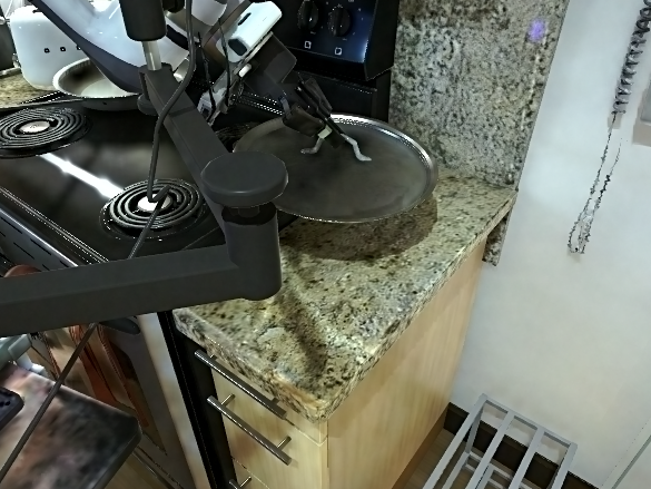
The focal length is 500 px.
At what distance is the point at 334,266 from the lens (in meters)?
0.806

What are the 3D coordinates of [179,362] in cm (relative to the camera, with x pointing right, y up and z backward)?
(-23.6, -19.1, -82.0)

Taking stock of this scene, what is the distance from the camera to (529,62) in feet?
2.757

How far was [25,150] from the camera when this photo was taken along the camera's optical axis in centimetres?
106.6

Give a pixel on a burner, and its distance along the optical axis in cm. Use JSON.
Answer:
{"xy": [40, 142], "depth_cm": 100.9}

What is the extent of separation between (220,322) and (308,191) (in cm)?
22.3

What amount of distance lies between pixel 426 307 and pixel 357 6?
0.555 meters

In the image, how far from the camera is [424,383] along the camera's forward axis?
3.692ft

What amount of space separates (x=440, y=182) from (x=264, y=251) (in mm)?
800

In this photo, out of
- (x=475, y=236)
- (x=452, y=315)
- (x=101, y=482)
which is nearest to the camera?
(x=101, y=482)

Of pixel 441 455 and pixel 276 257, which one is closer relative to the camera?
pixel 276 257

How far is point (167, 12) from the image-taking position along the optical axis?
54.1cm

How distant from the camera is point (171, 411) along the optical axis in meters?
0.856

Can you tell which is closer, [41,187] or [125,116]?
[41,187]

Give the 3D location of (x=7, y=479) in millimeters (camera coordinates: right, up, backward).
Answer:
(-333, -246, -532)

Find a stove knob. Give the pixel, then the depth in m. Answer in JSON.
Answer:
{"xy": [308, 22], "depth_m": 0.948}

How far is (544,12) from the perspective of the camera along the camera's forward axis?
31.00 inches

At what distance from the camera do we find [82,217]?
824 mm

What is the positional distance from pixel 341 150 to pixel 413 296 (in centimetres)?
24.8
